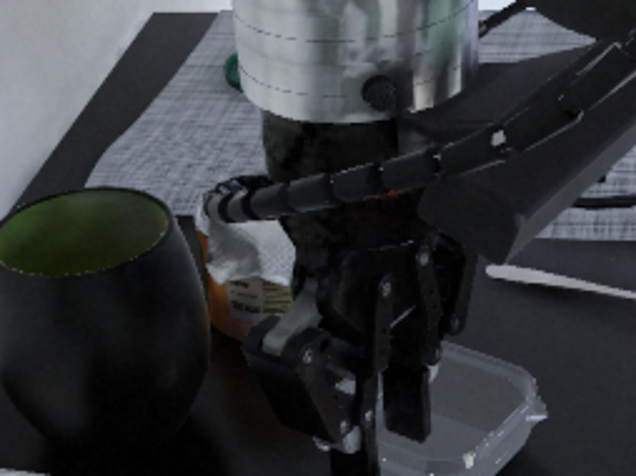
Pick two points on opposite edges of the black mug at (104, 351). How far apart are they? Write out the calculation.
Physical span ≈ 13.2 cm
Edges: (64, 190), (131, 455)
Apparent span = sqrt((131 - 64)^2 + (455 - 190)^2) = 273 px
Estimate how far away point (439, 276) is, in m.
0.640
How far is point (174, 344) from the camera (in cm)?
67.3
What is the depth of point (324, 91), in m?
0.506
